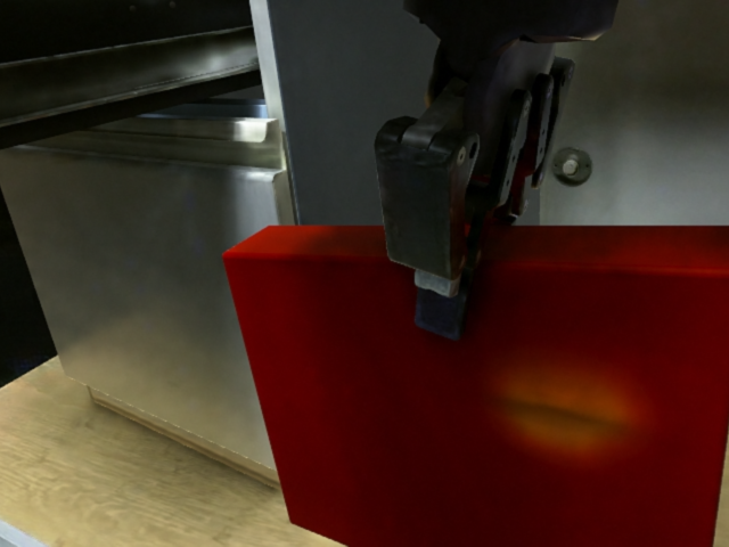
what is distance of the point at column 702, row 360 to the camera
Answer in a sentence. -> I'd estimate 22.6 cm.
what is distance of the point at column 497, row 492 to the camera
Answer in a sentence. -> I'd estimate 30.8 cm.
what is distance of the point at column 515, row 26 to the camera
Answer in a sentence. -> I'd estimate 19.6 cm.
